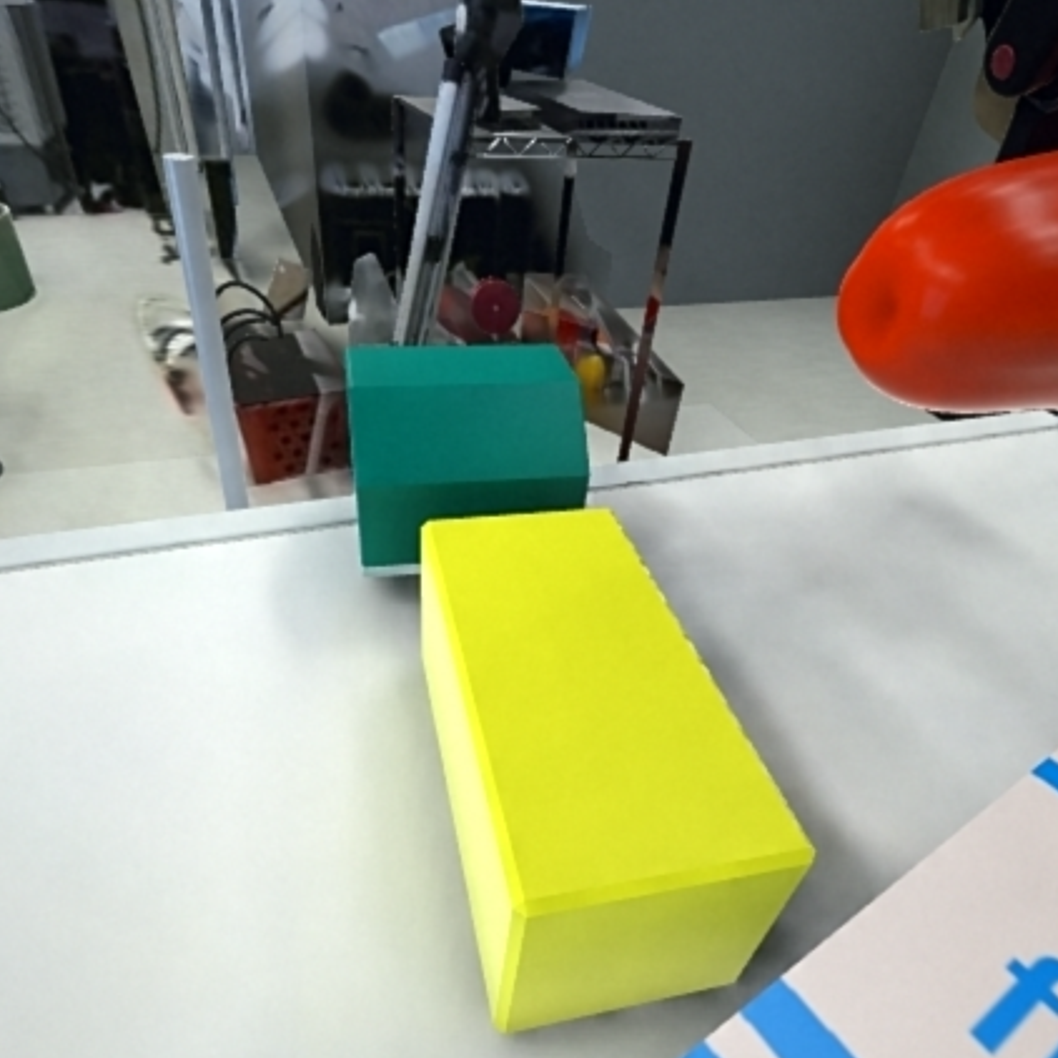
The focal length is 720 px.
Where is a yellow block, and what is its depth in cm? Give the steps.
Position in the image: (542, 640)
Edge pixels: (571, 511), (665, 997)
Span in the image = √((665 − 571)² + (997 − 511)²) = 495 px
Physical span ≈ 6.1 cm
Depth = focal length × physical span ÷ span in the image = 720 × 6.1 ÷ 495 = 8.9 cm
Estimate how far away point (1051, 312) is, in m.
0.109
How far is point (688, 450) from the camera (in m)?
1.908
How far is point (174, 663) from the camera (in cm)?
11.6
